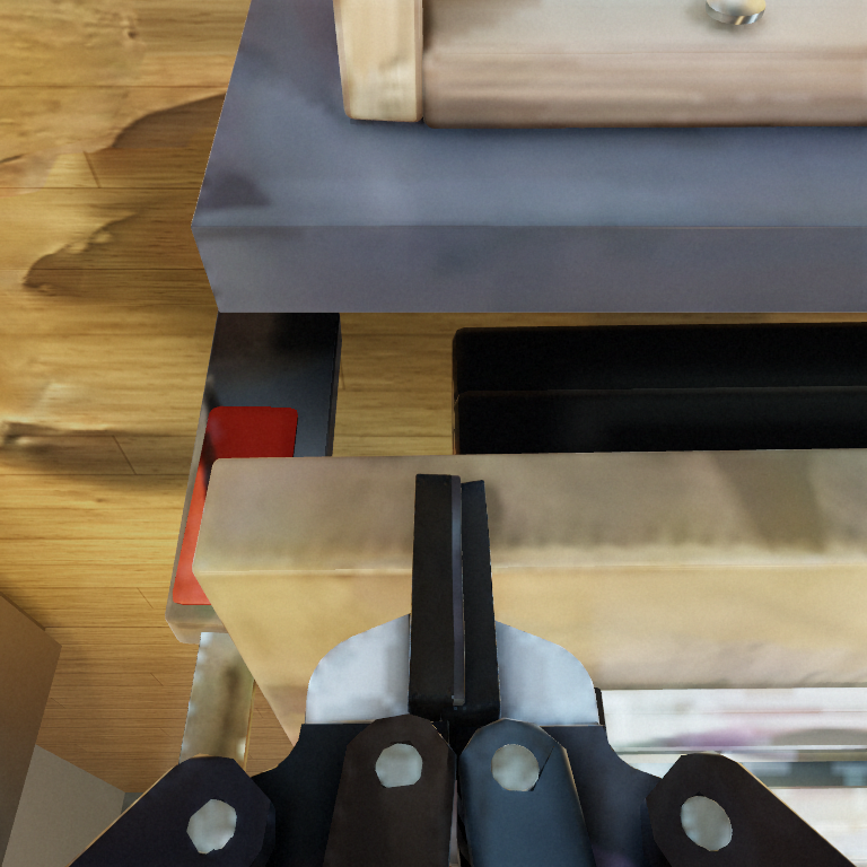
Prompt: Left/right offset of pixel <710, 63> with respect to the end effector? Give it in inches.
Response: 1.6in right, roughly.

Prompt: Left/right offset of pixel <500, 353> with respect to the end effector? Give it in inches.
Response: 0.5in right, roughly.

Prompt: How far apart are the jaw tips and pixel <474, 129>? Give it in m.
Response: I estimate 0.064m.

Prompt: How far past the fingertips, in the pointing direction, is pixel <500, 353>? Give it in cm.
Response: Estimated 6.8cm.

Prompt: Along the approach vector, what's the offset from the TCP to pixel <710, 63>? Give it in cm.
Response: Something like 4.8cm.

